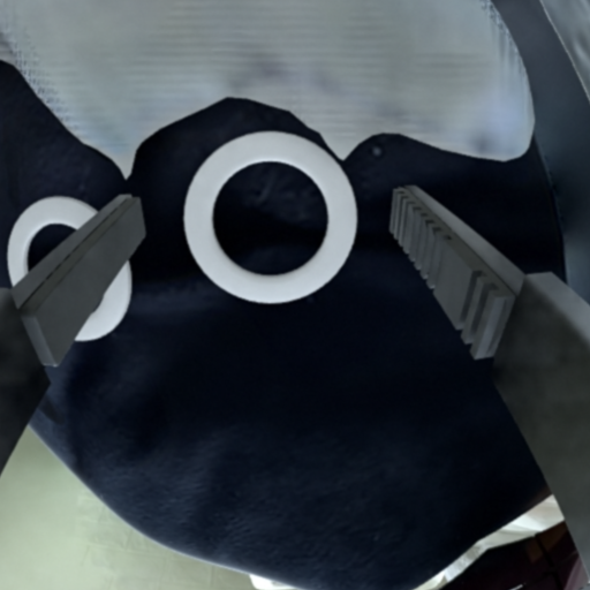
Which one is more in the foreground, point (537, 22) or point (334, 536)?

point (537, 22)

Please compute the straight-line distance between point (353, 528) and point (473, 425). (Unit: m)

~0.069 meters

Out of point (80, 81) and point (203, 556), which is closer in?

point (80, 81)

Point (334, 536) to point (80, 81), how far? (Unit: m)

~0.198 meters

I'd like the distance from the camera to point (473, 425). (Unit: m)

~0.145 meters

Point (353, 528) or point (357, 106), farther from camera?

point (353, 528)

Please give distance of point (537, 22) from point (357, 106). (Unit: m)

~0.091 meters

